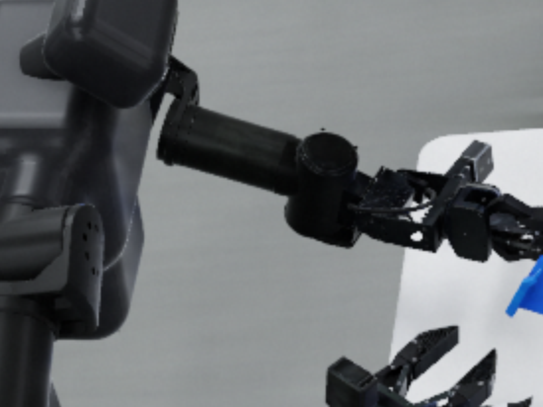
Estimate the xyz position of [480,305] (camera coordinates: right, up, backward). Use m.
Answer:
(0.257, -0.125, -2.866)

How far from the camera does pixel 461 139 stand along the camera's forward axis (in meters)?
3.109

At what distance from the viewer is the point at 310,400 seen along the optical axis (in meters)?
3.881

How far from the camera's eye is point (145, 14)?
7.418 ft

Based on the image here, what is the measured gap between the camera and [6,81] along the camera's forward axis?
2.306 metres

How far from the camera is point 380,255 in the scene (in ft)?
13.475

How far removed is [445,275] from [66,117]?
2.620 feet

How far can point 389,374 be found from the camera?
2384 millimetres

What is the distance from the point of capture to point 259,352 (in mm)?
3989

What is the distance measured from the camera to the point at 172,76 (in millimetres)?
2859

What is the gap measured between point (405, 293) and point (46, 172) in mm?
788

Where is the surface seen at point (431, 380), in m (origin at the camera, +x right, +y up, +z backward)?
(0.191, -0.211, -2.788)

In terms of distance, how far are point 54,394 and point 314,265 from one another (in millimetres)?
1420

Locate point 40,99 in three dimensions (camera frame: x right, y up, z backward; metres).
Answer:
(-0.225, 0.101, -2.281)

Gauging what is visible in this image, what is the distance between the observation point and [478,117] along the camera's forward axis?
4331mm

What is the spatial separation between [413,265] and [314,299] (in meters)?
1.124
